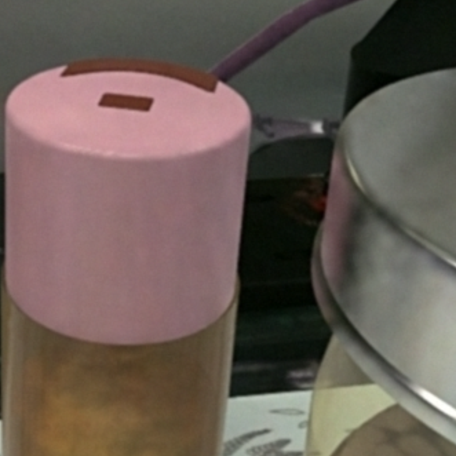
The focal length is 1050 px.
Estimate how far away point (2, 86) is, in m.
0.514
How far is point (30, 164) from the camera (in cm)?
18.4
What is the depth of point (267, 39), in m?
0.322
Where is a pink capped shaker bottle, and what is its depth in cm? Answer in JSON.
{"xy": [116, 412], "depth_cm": 19.5}
